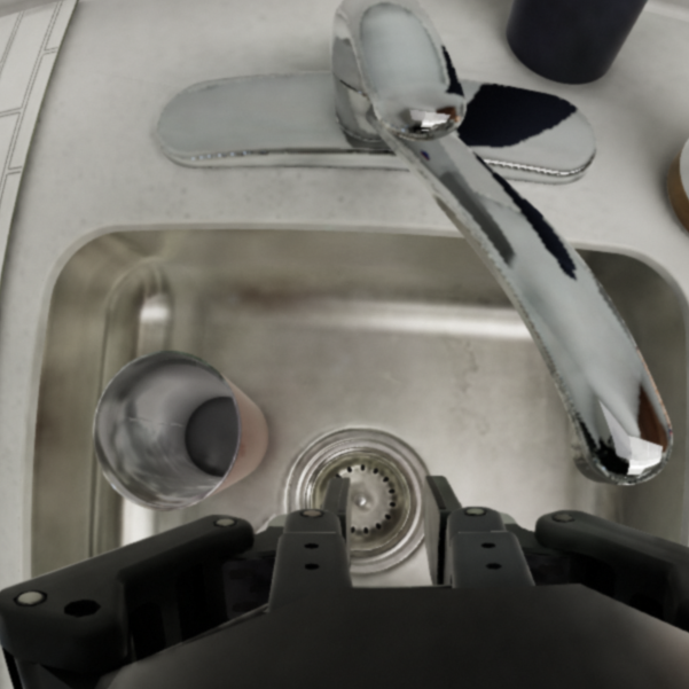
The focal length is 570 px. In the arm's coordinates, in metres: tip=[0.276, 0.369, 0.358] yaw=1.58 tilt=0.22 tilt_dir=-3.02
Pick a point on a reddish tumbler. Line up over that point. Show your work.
Reddish tumbler: at (198, 445)
Going straight down, the gripper lands at: (384, 473)
Offset right in the picture ≈ -0.144 m
Offset up in the picture ≈ 0.021 m
Picture right, in the arm's axes = (cos(yaw), sin(yaw)) = (cos(1.58), sin(1.58)) = (-0.009, 1.000)
Picture up, in the arm's axes = (-sin(yaw), cos(yaw)) = (-1.000, -0.009)
Move = offset right × picture right + offset up × picture up = -0.144 × (-0.009, 1.000) + 0.021 × (-1.000, -0.009) = (-0.020, -0.144) m
Goal = tip + move = (0.276, 0.369) + (-0.020, -0.144) = (0.256, 0.225) m
Length of the move = √((-0.020)² + (-0.144)²) = 0.145 m
Lined up before the move (within 0.02 m)? 0.145 ≥ 0.02, so no
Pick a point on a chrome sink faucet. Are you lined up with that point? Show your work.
Chrome sink faucet: at (398, 28)
Going straight down, the gripper lands at: (384, 473)
Offset right in the picture ≈ 0.005 m
Offset up in the picture ≈ 0.159 m
Picture right, in the arm's axes = (cos(yaw), sin(yaw)) = (cos(1.58), sin(1.58)) = (-0.009, 1.000)
Picture up, in the arm's axes = (-sin(yaw), cos(yaw)) = (-1.000, -0.009)
Move = offset right × picture right + offset up × picture up = 0.005 × (-0.009, 1.000) + 0.159 × (-1.000, -0.009) = (-0.159, 0.004) m
Goal = tip + move = (0.276, 0.369) + (-0.159, 0.004) = (0.117, 0.373) m
Length of the move = √((-0.159)² + 0.004²) = 0.159 m
Lined up (within 0.02 m)? 0.159 ≥ 0.02, so no
